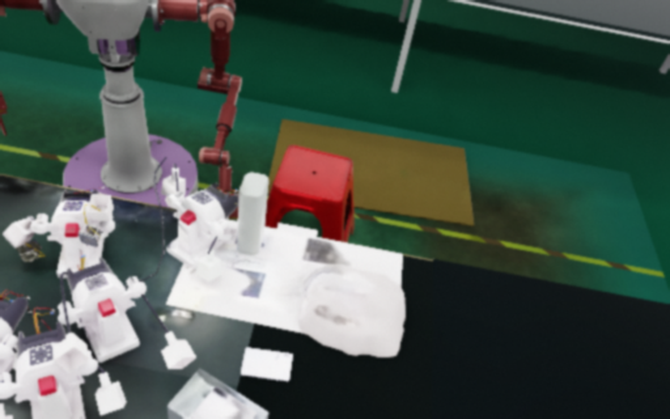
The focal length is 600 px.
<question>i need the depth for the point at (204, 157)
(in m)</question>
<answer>Approximately 2.19 m</answer>
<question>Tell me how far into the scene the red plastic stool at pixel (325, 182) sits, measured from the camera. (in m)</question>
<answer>Approximately 2.54 m</answer>
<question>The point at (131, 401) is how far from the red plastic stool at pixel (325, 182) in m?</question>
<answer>Approximately 1.30 m</answer>
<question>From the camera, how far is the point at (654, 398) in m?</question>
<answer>Approximately 1.68 m</answer>
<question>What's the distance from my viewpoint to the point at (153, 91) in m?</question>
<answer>Approximately 3.59 m</answer>
